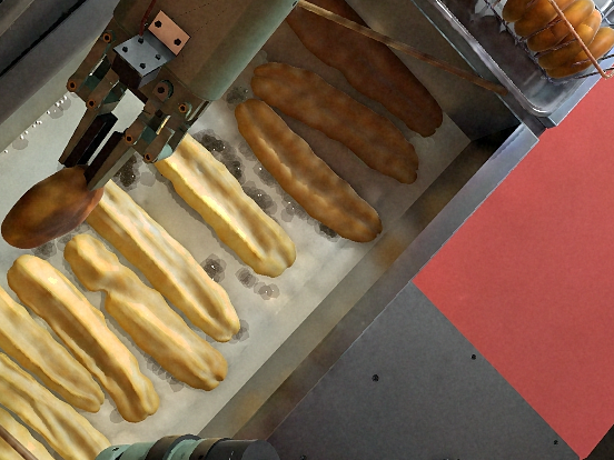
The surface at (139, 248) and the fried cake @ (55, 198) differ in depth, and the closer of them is the fried cake @ (55, 198).
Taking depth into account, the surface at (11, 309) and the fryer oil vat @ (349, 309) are 429 mm apart.
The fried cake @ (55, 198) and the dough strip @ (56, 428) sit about 549 mm from each other.
